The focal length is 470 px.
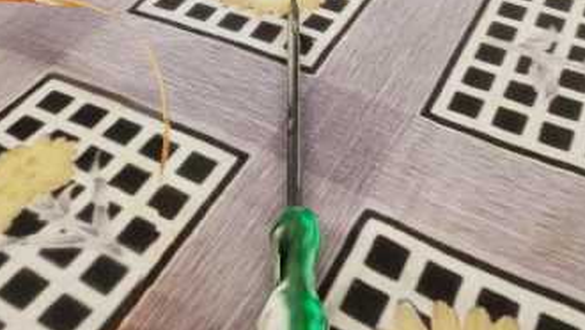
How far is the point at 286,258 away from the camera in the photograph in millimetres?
157

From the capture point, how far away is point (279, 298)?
14.7 cm

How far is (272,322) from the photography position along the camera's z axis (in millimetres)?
141

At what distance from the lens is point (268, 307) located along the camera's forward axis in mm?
146

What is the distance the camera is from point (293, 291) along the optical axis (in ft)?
0.484
